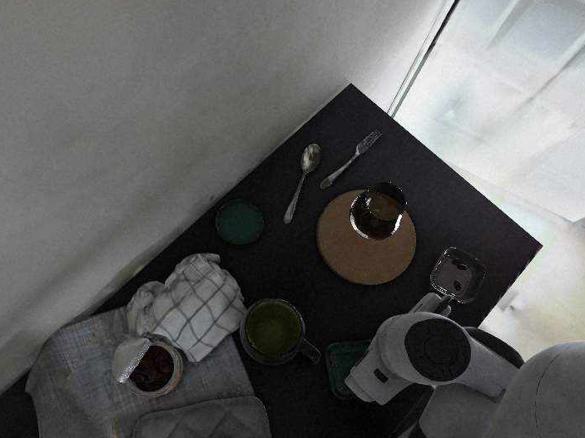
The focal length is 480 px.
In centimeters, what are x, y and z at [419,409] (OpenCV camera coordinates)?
(37.2, 55.7, 140.3)

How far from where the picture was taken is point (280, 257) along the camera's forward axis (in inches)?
34.25

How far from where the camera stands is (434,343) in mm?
539

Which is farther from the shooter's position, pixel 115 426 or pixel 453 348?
pixel 115 426

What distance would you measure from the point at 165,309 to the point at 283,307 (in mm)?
194

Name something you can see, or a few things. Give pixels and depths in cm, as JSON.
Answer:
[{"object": "can", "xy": [131, 357], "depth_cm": 72.1}, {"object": "round green lid", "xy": [233, 219], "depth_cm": 88.2}, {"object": "white checked cloth", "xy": [215, 304], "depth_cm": 78.8}, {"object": "dark green mug", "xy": [261, 327], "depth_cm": 82.0}, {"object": "glass cup", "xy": [389, 209], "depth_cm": 88.6}, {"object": "clear plastic container", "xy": [469, 285], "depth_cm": 88.1}]

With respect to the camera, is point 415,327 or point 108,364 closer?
point 415,327

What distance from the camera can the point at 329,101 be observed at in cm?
98.4

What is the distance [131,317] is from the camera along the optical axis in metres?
0.770

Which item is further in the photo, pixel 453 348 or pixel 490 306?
pixel 490 306

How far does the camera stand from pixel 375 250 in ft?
2.884

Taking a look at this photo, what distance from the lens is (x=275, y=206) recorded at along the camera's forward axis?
900 mm

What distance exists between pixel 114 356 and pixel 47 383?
0.138 m

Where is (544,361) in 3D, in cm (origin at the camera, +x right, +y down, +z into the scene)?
(19.3, 11.0, 37.0)

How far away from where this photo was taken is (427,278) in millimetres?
881

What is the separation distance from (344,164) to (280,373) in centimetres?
41.1

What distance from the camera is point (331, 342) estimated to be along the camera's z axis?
830 millimetres

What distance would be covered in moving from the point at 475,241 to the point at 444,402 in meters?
0.418
